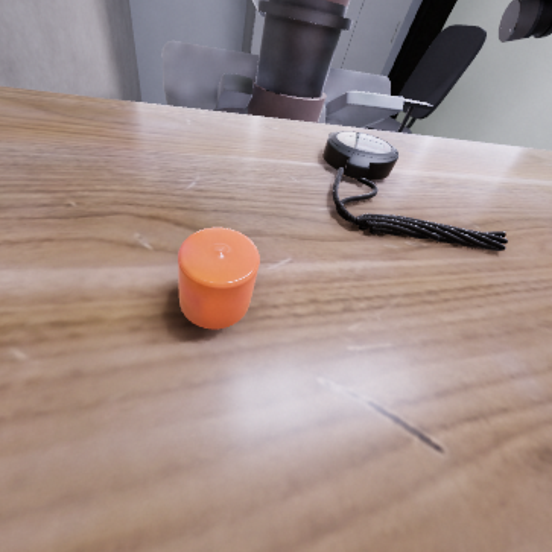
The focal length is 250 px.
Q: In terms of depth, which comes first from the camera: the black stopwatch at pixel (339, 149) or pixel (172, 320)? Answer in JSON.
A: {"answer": "pixel (172, 320)"}
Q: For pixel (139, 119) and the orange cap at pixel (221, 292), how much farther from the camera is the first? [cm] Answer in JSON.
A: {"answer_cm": 10.5}
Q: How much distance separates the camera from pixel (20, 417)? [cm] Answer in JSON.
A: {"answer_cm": 6.4}
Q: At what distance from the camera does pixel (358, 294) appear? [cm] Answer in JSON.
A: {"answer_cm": 11.6}
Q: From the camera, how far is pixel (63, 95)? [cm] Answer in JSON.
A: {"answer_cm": 17.8}
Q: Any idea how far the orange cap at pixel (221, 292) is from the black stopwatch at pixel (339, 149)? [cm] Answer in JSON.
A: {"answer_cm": 16.3}
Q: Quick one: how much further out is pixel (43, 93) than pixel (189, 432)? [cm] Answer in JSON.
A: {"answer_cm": 10.0}
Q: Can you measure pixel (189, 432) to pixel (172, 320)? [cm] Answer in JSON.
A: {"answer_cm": 3.3}
